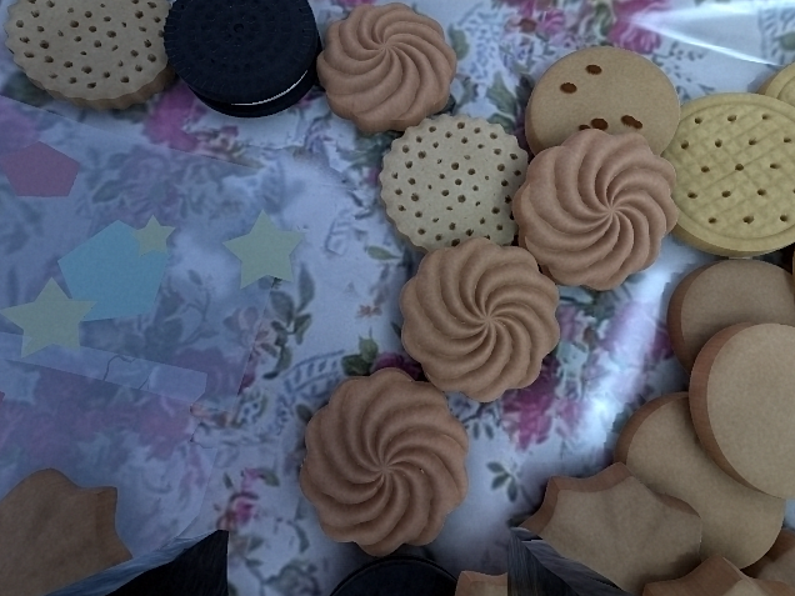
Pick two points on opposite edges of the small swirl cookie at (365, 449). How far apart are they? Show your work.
Physical size: about 4.0 cm
Endpoints: (316, 412), (448, 512)
Size in pixels = sqrt((448 - 316)^2 + (512 - 412)^2) = 166 px
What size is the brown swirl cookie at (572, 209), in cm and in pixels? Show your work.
Physical size: about 4.3 cm
Endpoints: (512, 209), (677, 209)
Size in pixels = 677 - 512 = 165 px
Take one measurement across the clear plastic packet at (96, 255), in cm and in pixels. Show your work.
Physical size: about 6.4 cm
Endpoints: (71, 348), (130, 138)
Size in pixels = sqrt((130 - 71)^2 + (348 - 138)^2) = 218 px
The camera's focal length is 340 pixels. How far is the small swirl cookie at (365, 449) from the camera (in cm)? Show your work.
Depth = focal length * physical size / size in pixels = 340 * 4.0 / 166 = 8.2 cm
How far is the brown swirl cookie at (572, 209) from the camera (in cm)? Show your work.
Depth = focal length * physical size / size in pixels = 340 * 4.3 / 165 = 8.9 cm
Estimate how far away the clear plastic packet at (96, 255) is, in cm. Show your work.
Depth = focal length * physical size / size in pixels = 340 * 6.4 / 218 = 10.0 cm
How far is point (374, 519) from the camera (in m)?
0.082
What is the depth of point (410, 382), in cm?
9.0
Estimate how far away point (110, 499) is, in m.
0.083
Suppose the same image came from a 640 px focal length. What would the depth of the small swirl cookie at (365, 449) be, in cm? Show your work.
Depth = focal length * physical size / size in pixels = 640 * 4.0 / 166 = 15.4 cm
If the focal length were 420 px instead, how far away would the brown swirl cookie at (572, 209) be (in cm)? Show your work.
Depth = focal length * physical size / size in pixels = 420 * 4.3 / 165 = 10.9 cm
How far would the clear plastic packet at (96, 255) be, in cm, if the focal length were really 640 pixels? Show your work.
Depth = focal length * physical size / size in pixels = 640 * 6.4 / 218 = 18.8 cm
